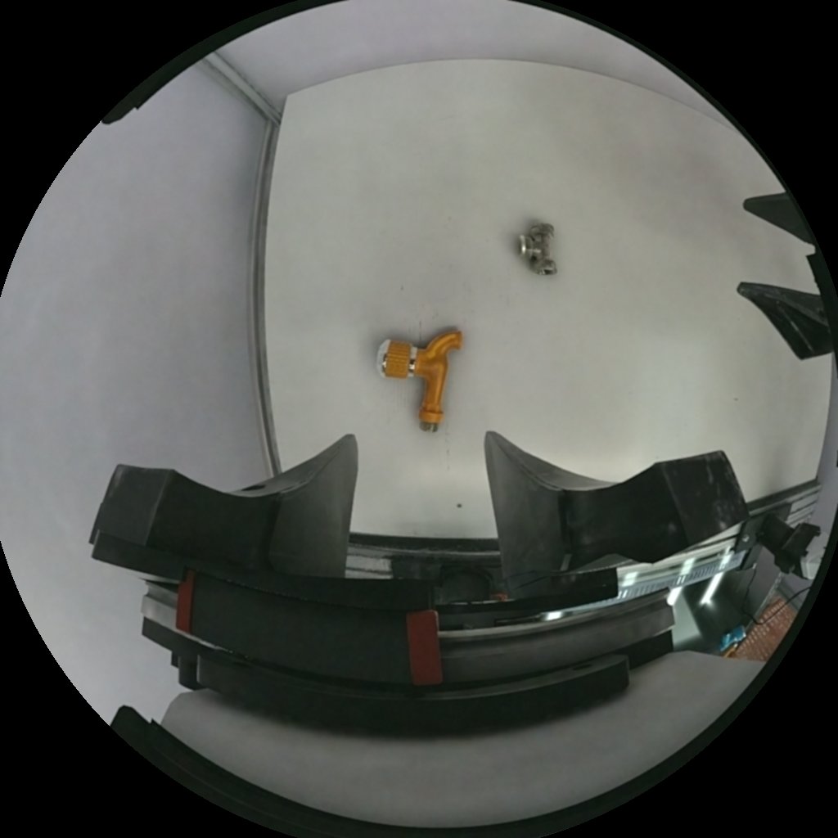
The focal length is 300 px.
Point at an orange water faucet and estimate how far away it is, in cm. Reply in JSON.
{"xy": [393, 353], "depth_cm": 28.6}
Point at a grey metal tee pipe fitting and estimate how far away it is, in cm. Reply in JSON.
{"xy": [529, 249], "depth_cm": 25.5}
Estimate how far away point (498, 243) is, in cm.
28.0
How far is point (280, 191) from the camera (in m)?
0.297
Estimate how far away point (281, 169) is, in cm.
28.9
